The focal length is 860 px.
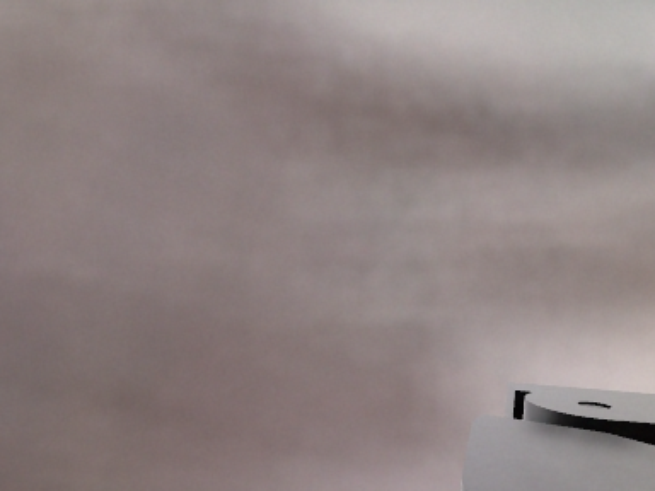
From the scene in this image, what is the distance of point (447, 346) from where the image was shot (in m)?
0.193

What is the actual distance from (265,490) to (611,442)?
122 millimetres

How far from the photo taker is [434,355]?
0.629 feet

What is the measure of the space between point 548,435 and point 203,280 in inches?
4.44

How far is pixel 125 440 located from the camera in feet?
0.552

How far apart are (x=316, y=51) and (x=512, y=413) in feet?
0.371

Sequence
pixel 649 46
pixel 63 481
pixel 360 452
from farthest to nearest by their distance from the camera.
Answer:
pixel 649 46
pixel 360 452
pixel 63 481

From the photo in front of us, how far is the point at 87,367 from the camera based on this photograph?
16.5 centimetres

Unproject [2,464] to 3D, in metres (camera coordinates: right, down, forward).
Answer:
(-0.061, 0.041, 0.161)

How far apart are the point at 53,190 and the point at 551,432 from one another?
118 mm

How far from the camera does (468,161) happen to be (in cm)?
19.2

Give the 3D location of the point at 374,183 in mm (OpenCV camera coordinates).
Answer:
(10, -13, 185)

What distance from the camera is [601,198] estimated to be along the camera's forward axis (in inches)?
8.10

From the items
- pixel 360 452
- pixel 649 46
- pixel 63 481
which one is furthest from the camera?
pixel 649 46

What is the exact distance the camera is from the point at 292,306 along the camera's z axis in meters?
0.179

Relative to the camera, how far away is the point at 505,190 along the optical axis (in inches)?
7.73

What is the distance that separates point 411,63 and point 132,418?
9.5cm

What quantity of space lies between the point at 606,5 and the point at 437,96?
0.051 metres

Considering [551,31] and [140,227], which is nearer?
[140,227]

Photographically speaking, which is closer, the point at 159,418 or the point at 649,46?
the point at 159,418

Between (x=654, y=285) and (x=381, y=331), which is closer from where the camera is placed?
(x=381, y=331)

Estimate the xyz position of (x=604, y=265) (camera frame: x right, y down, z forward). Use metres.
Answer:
(0.067, 0.005, 0.207)

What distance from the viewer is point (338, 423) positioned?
0.604 feet
